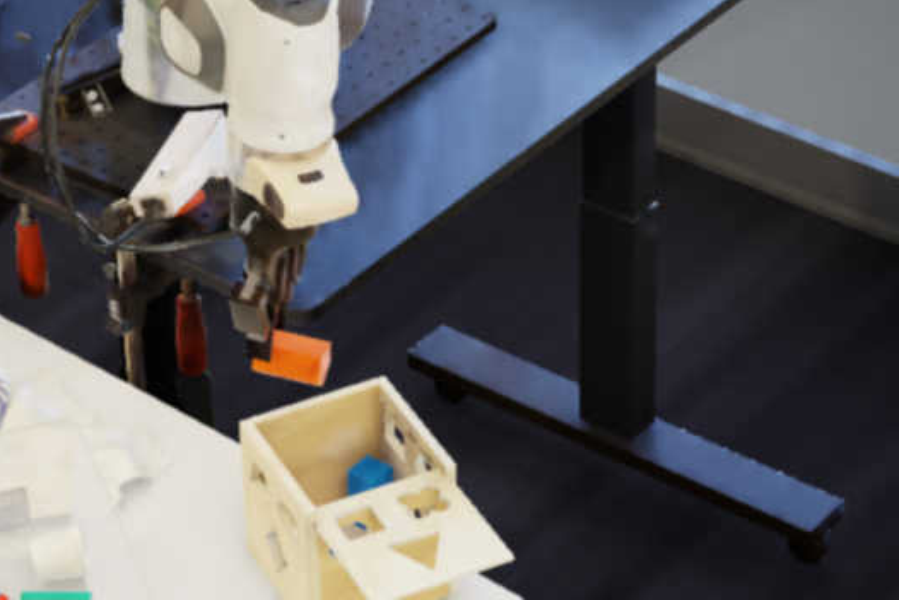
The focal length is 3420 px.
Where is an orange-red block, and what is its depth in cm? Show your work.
Position in the image: (294, 354)
Edges: (287, 379), (297, 335)
Span in pixels = sqrt((297 - 287)^2 + (379 - 335)^2) = 45 px
Actual span: about 3.9 cm
Distance = focal length * actual span / span in pixels = 3420 * 3.9 / 45 = 296.4 cm
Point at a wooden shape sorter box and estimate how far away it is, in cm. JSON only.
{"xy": [299, 525], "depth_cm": 287.0}
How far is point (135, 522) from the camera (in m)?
3.06
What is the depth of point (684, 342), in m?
4.51
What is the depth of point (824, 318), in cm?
454.2
